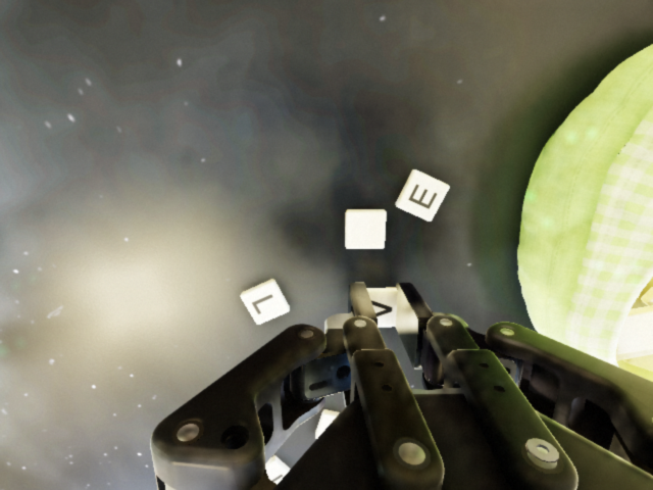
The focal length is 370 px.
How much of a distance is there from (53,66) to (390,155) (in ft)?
0.47

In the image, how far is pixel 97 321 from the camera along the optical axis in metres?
0.19

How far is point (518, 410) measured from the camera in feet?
0.26

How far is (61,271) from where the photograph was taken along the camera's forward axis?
7.02 inches

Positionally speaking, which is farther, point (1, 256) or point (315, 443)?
point (1, 256)

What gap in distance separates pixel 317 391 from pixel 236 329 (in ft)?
0.28

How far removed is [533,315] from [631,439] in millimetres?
94

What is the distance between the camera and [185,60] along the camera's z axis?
151 millimetres

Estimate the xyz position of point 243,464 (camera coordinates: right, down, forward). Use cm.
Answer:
(-1.7, 4.4, 7.3)

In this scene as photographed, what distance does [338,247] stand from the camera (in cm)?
17.9

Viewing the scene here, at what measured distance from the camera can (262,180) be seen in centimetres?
16.8

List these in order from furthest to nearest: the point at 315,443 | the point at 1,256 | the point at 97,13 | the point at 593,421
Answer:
the point at 1,256
the point at 97,13
the point at 593,421
the point at 315,443

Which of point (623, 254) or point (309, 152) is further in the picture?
point (309, 152)

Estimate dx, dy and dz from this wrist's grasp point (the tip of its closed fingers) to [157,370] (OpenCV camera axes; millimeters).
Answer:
(-115, 41, 26)

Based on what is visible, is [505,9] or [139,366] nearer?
[505,9]

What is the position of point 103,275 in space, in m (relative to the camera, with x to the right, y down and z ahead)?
(-0.109, 0.015, 0.180)

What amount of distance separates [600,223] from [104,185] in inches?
7.94

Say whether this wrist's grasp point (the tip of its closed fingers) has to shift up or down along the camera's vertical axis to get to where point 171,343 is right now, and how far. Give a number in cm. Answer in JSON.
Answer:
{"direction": "down", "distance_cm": 2.5}

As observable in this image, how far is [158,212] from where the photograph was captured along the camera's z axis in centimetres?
17.1

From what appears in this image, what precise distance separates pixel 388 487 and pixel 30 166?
18.8 centimetres

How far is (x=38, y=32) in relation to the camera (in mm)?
147

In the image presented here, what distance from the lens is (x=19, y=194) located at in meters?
0.17

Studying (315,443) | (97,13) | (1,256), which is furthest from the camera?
(1,256)

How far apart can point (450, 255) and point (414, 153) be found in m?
0.05

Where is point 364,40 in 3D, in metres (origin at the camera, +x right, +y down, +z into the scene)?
(0.016, -0.084, 0.151)

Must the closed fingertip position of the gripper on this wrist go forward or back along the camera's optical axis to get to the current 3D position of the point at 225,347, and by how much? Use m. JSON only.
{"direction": "forward", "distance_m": 0.023}

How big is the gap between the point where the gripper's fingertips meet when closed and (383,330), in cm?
3.0
